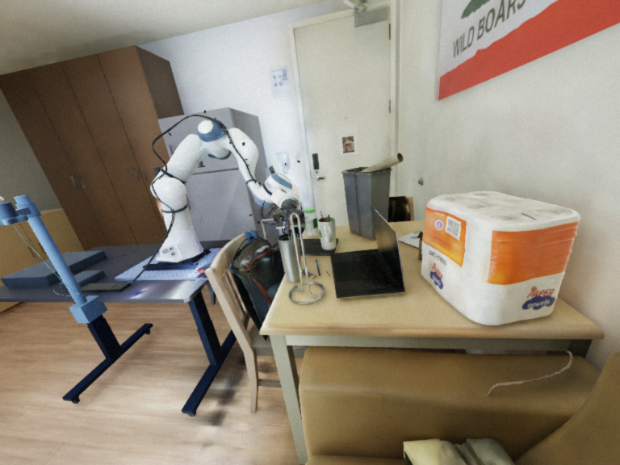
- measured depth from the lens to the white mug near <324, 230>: 110 cm
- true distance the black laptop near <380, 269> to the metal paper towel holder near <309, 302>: 33 cm
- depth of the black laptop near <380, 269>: 91 cm
